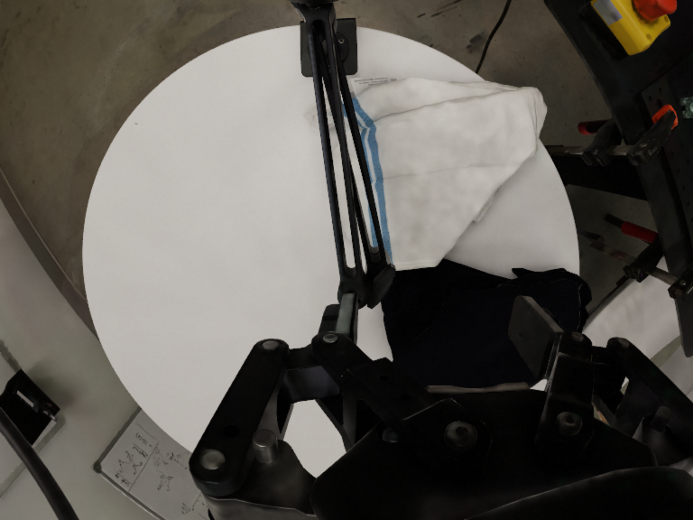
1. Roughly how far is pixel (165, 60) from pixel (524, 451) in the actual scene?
57.0 inches
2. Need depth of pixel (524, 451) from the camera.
2.6 inches
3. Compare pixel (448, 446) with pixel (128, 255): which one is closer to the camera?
Pixel (448, 446)
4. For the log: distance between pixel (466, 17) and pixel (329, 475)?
52.1 inches
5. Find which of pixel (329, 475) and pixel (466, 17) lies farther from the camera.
Pixel (466, 17)
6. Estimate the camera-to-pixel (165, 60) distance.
42.0 inches
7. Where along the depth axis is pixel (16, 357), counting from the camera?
36.2 inches
